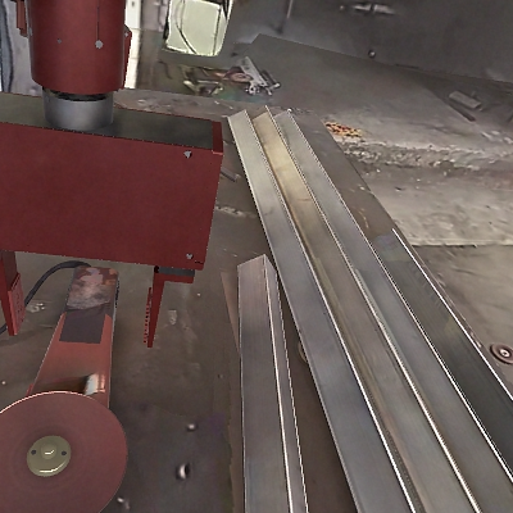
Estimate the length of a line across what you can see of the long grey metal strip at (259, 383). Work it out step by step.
True size ≈ 5.4 cm
Edge pixels: (240, 384), (291, 383)
Size in the image = sqrt((291 - 240)^2 + (384 - 383)^2) = 51 px
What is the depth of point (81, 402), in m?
0.37
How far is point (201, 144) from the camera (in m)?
0.26
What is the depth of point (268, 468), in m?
0.41
